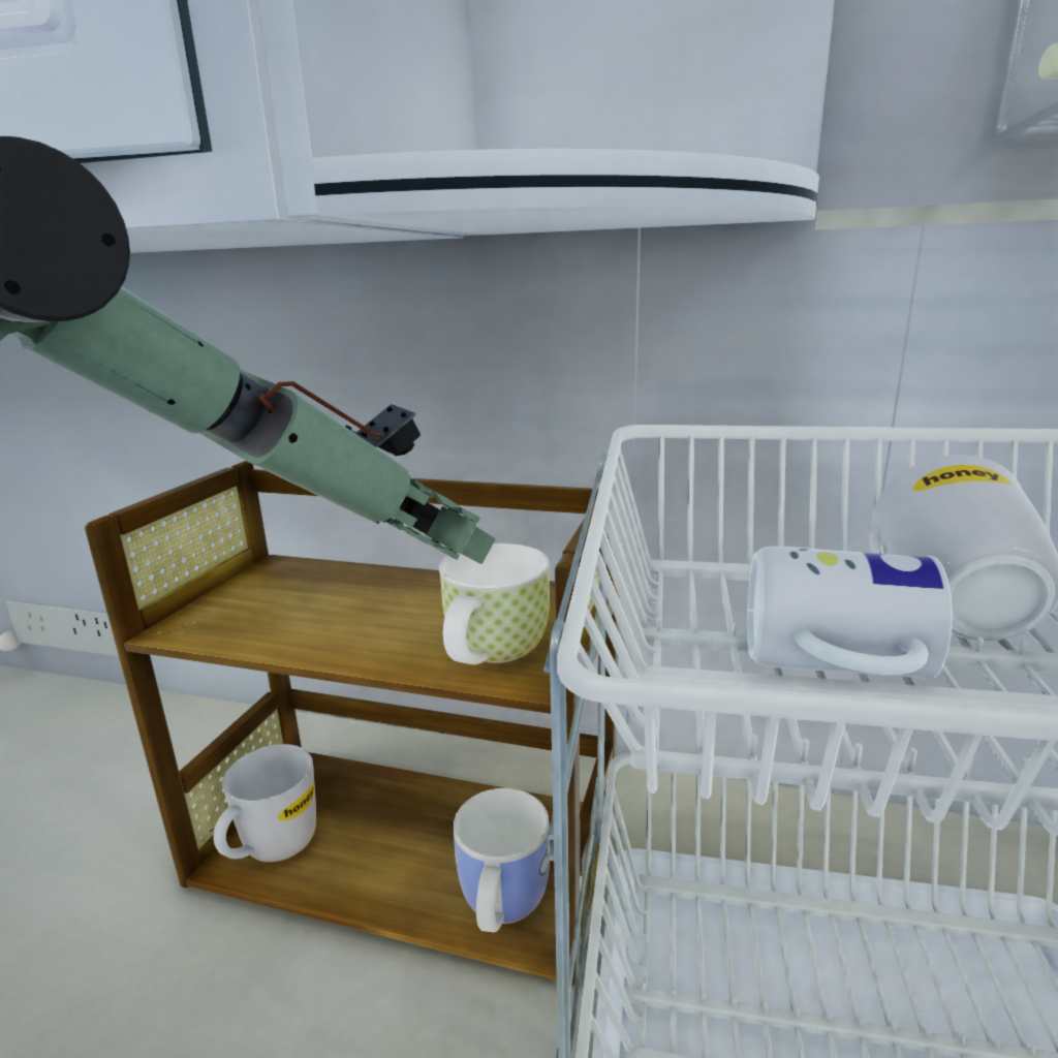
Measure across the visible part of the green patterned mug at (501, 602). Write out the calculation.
True size ≈ 8.0 cm
Endpoints: (443, 605), (549, 600)
Apparent size = √((549 − 443)² + (605 − 600)²) = 106 px
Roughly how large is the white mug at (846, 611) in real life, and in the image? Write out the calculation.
True size ≈ 10.2 cm
Endpoints: (747, 605), (952, 619)
Apparent size = √((952 − 747)² + (619 − 605)²) = 205 px
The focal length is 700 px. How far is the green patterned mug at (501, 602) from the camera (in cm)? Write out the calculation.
Distance = focal length × true size ÷ apparent size = 700 × 8.0 ÷ 106 = 52.8 cm
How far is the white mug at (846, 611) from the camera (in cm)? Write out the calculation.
Distance = focal length × true size ÷ apparent size = 700 × 10.2 ÷ 205 = 34.8 cm
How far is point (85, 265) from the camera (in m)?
0.240
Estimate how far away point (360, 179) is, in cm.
39.5
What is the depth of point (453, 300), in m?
0.705
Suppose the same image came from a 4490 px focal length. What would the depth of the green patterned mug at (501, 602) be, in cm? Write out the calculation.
Distance = focal length × true size ÷ apparent size = 4490 × 8.0 ÷ 106 = 338.9 cm
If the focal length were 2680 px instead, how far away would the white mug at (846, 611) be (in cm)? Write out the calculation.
Distance = focal length × true size ÷ apparent size = 2680 × 10.2 ÷ 205 = 133.3 cm
